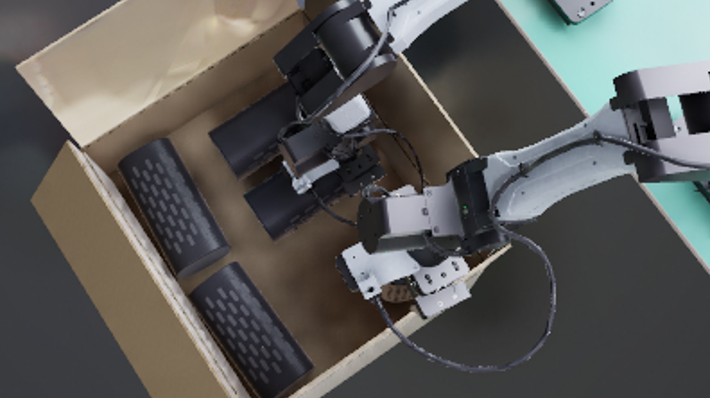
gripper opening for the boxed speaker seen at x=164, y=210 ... 0.1 meters
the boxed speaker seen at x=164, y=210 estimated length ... 0.2 meters
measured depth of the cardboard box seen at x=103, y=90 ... 1.6 meters
